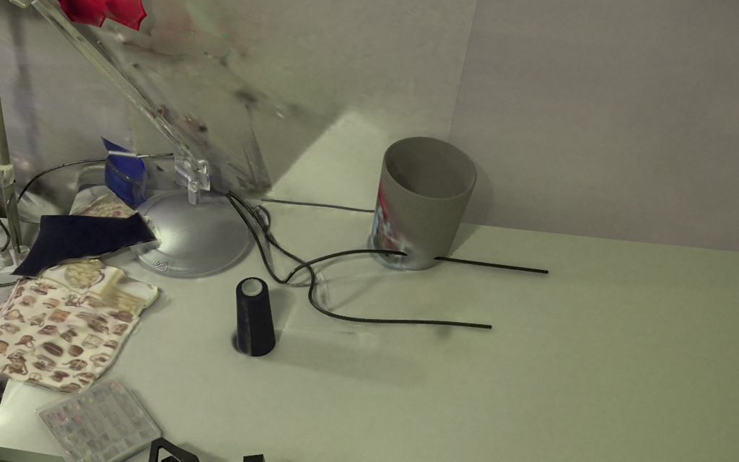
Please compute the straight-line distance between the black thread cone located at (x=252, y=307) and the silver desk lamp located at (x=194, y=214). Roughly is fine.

0.3 metres

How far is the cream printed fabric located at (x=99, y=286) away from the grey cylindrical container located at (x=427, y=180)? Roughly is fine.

0.5 metres

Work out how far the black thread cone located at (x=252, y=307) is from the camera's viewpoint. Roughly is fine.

1.5 metres

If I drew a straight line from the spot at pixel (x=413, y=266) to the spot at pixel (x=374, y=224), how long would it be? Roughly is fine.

0.1 metres

